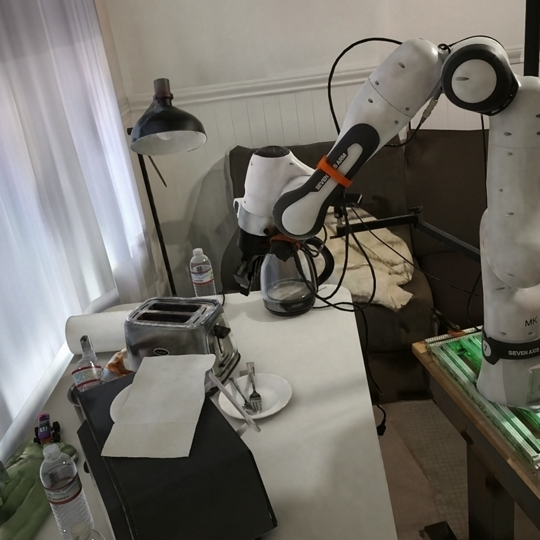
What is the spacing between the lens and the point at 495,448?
49.82 inches

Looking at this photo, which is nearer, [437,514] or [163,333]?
[163,333]

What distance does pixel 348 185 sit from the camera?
1.139 meters

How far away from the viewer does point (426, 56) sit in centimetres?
105.8

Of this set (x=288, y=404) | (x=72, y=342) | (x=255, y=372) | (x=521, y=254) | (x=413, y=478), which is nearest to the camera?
(x=521, y=254)

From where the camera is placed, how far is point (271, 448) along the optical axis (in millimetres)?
1296

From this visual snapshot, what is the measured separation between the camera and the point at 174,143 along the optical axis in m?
1.711

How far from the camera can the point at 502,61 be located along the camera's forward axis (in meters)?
0.984

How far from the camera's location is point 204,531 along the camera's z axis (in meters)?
1.002

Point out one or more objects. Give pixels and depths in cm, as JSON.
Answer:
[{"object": "toy truck", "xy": [45, 418], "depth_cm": 142.9}, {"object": "clear water bottle", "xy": [203, 282], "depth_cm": 183.7}, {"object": "floor lamp", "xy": [155, 128], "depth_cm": 152.7}, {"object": "white paper towel", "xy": [175, 425], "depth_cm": 104.7}, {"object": "silver fork", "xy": [253, 395], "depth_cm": 144.6}]

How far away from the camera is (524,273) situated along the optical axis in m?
1.074

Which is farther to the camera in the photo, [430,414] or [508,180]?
[430,414]

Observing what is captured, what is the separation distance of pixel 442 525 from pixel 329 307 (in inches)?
29.45

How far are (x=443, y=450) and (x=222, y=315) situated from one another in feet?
3.924

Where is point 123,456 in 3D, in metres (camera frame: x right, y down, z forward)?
(-0.240, 0.305, 1.016)

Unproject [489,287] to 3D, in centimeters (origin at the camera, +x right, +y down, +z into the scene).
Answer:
(43.5, 3.5, 123.2)

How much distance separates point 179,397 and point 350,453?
14.78 inches

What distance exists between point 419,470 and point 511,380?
107.3cm
